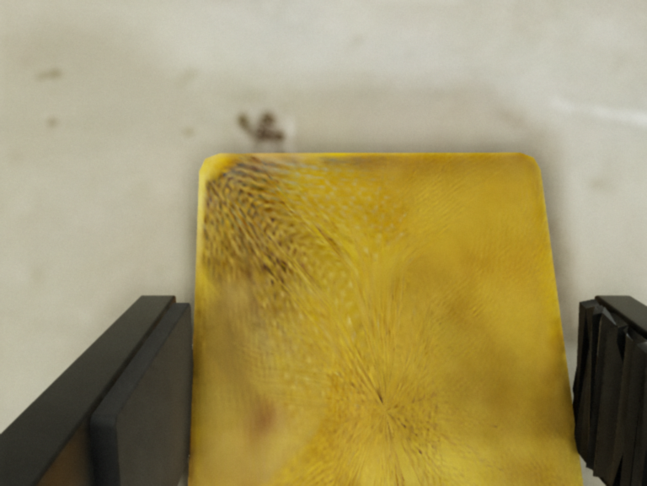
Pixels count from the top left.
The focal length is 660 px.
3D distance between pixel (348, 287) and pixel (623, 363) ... 50 mm.
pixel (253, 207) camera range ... 134 mm.
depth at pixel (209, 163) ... 136 mm.
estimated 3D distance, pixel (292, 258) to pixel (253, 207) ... 13 mm.
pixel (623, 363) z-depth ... 105 mm.
